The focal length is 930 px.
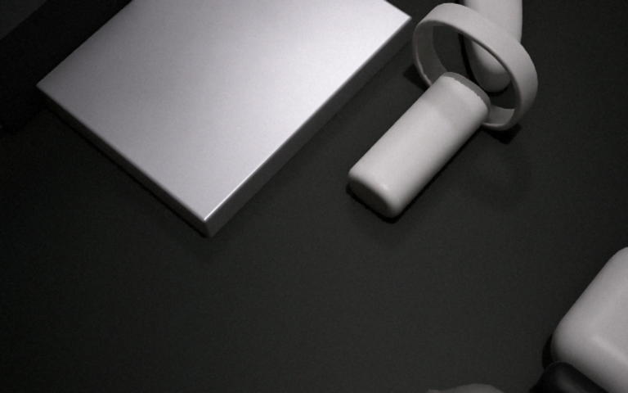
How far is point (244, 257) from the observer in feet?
1.976

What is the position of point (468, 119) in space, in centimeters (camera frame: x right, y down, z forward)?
(10.1, -5.0, 60.9)

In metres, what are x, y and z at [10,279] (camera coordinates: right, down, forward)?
(-0.196, 0.054, 0.603)

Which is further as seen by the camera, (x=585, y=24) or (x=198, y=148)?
(x=585, y=24)

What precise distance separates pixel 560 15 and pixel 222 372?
354 millimetres

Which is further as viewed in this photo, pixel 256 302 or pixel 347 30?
pixel 347 30

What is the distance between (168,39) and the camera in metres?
0.655

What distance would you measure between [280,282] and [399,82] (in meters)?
0.172

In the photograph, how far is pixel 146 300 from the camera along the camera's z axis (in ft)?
1.941

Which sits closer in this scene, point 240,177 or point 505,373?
point 505,373

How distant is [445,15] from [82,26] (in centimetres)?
25.1

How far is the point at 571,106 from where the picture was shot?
644mm

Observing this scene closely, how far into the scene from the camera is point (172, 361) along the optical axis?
1.876ft

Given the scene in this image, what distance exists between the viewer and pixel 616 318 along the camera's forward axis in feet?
1.697

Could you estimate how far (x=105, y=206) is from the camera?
625mm

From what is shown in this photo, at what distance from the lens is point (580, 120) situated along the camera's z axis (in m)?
0.638

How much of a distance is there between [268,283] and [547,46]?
0.872 feet
